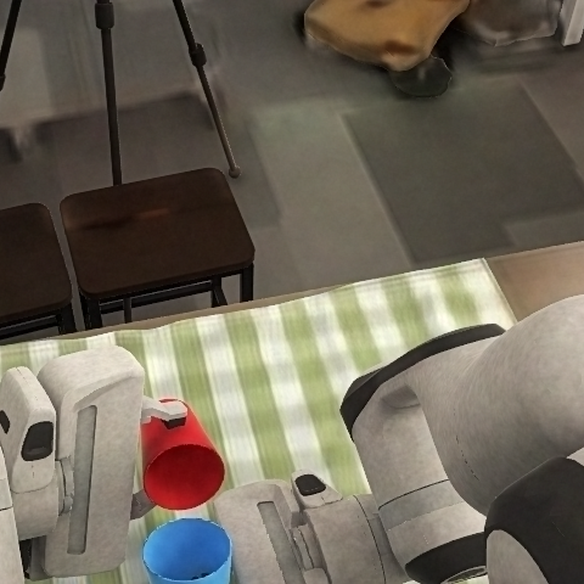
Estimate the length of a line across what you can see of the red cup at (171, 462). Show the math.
Physical span ≈ 6.3 cm
Opposite edges: (143, 480), (210, 440)
Span in pixels = sqrt((210 - 143)^2 + (480 - 440)^2) = 78 px
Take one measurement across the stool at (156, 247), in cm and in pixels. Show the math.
Physical span ≈ 30.5 cm
Opposite edges: (73, 264), (247, 230)
Span in pixels = sqrt((247 - 73)^2 + (264 - 230)^2) = 177 px
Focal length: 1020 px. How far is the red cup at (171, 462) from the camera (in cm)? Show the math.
Distance from the camera = focal length * physical span / span in pixels = 1020 * 6.3 / 78 = 82.4 cm
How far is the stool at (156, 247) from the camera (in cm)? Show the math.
Distance from the camera = focal length * physical span / span in pixels = 1020 * 30.5 / 177 = 175.8 cm
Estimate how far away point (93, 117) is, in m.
2.686
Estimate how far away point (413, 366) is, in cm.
70.1
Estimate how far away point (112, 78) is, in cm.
183.2
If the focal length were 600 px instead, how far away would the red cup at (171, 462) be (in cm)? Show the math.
Distance from the camera = focal length * physical span / span in pixels = 600 * 6.3 / 78 = 48.5 cm
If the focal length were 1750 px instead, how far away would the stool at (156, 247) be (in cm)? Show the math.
Distance from the camera = focal length * physical span / span in pixels = 1750 * 30.5 / 177 = 301.6 cm
